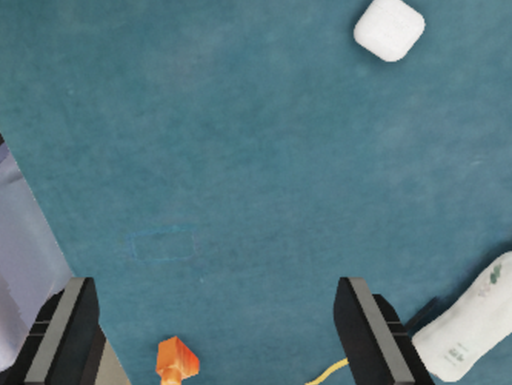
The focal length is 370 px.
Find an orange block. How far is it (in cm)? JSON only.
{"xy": [174, 350], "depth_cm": 49.8}
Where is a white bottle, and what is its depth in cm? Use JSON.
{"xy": [492, 296], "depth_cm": 42.8}
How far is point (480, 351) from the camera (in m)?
0.45
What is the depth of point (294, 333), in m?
0.52
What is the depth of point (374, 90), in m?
0.36
